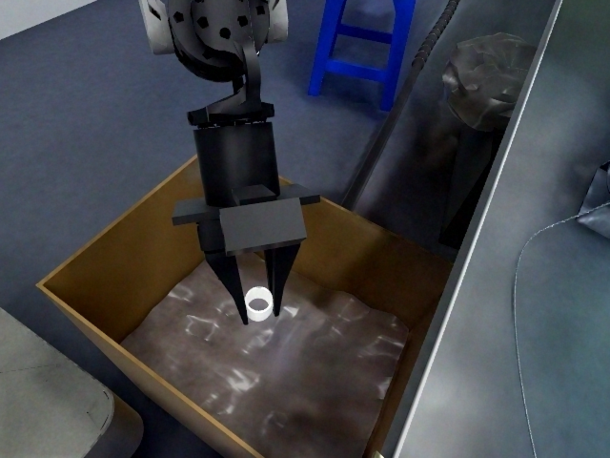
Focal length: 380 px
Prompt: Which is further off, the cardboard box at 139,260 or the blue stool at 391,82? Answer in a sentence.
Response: Of the pair the cardboard box at 139,260 and the blue stool at 391,82, the one farther out is the blue stool.

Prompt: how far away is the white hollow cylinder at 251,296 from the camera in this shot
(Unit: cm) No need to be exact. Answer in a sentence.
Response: The white hollow cylinder at 251,296 is at a depth of 32 centimetres.

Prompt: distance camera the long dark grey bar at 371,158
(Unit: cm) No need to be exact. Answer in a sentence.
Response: From where the picture was taken, the long dark grey bar at 371,158 is about 129 centimetres away.

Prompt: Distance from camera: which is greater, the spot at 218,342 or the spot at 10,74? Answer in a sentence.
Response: Ranking the spot at 218,342 and the spot at 10,74 by depth, the farther comes out as the spot at 10,74.

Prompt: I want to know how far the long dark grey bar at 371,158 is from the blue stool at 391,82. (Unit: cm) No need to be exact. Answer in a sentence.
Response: A string stretched from the long dark grey bar at 371,158 to the blue stool at 391,82 would measure 37 centimetres.

